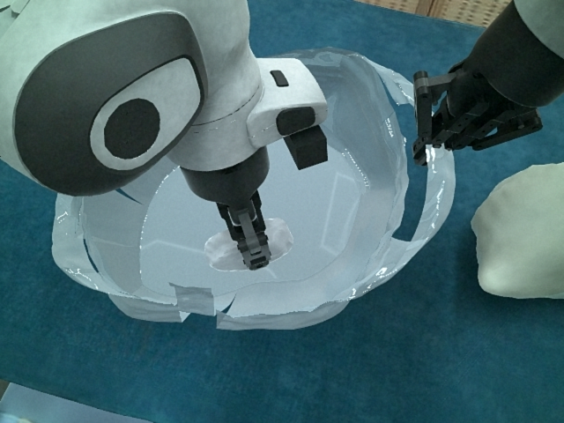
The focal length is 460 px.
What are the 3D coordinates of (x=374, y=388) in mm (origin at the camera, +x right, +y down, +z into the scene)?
(91, 173, 449)

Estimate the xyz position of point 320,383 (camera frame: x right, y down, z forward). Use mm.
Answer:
(38, 169, 448)

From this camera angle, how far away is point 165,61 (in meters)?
0.223

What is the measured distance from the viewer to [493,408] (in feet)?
1.466

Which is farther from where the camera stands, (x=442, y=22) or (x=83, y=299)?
(x=442, y=22)

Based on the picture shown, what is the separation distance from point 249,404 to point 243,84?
29.8cm

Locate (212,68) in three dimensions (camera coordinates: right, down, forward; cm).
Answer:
(-4.2, -8.6, 27.5)

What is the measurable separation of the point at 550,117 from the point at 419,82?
401 millimetres

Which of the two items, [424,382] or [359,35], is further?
[359,35]

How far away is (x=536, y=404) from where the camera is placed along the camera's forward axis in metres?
0.451

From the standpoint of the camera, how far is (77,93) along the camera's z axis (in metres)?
0.202

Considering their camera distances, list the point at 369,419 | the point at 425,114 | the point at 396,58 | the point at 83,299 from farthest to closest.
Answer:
the point at 396,58 > the point at 83,299 > the point at 369,419 > the point at 425,114

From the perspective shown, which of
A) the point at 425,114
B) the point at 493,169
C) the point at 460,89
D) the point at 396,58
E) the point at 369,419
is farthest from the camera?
the point at 396,58

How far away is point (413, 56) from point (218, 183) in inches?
18.95

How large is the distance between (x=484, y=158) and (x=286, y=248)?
31.0cm

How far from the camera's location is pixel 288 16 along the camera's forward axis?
73.7 cm

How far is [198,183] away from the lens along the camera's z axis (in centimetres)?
36.7

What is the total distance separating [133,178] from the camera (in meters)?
0.248

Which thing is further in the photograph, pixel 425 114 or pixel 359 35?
pixel 359 35

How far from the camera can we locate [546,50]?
0.299 meters

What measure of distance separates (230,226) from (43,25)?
0.812 ft

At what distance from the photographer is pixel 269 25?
0.721 meters

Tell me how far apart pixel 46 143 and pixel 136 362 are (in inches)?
11.82
